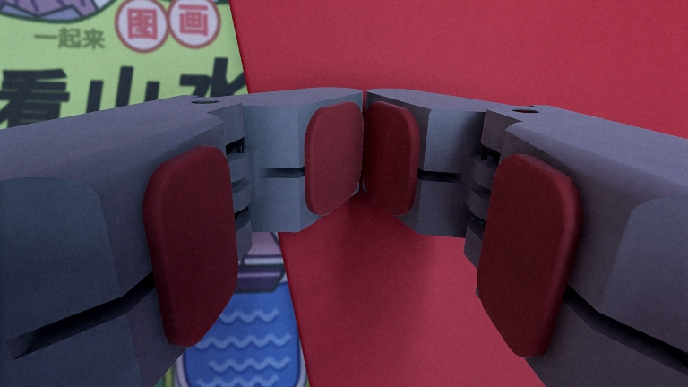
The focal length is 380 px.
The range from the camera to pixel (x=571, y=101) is 15.7 centimeters.
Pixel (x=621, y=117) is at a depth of 16.1 centimeters.
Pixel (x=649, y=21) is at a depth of 16.1 centimeters.
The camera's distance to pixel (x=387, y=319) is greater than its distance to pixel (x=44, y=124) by 9.1 centimeters.
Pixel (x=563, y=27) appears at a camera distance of 15.6 centimeters.
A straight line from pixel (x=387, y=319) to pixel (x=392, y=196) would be 6.3 centimeters long.
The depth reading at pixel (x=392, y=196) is 11.0 centimeters.
